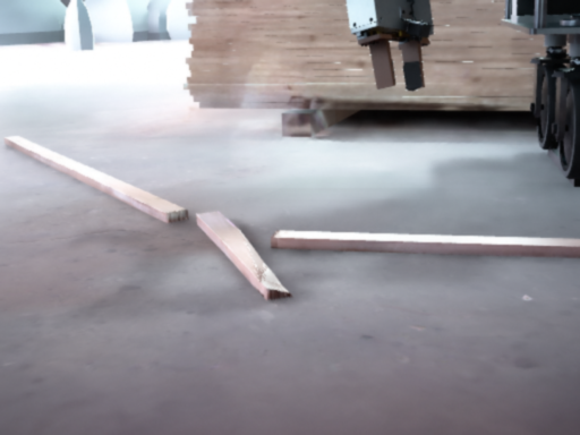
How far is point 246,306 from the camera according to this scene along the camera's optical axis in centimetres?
102.6

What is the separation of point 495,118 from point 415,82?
1.378 meters

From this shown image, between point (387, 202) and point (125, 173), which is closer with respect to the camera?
point (387, 202)

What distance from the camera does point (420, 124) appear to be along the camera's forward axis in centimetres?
243.3

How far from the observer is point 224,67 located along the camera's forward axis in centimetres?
239.5

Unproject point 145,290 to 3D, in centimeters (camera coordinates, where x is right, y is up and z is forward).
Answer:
(-18.7, -9.5, 109.7)

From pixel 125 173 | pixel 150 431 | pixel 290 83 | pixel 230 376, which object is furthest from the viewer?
pixel 290 83

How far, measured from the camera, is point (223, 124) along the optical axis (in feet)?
8.478

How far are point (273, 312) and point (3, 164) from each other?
4.106 feet

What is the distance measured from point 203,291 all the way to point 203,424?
35.4cm

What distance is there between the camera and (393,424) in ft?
2.403

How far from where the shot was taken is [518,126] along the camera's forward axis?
2.331m

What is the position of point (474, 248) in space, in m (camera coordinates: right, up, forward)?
(0.260, -0.044, 1.197)

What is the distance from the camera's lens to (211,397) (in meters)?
0.794

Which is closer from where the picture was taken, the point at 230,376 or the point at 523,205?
the point at 230,376

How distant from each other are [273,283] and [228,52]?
4.660 ft

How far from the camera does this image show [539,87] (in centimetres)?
183.0
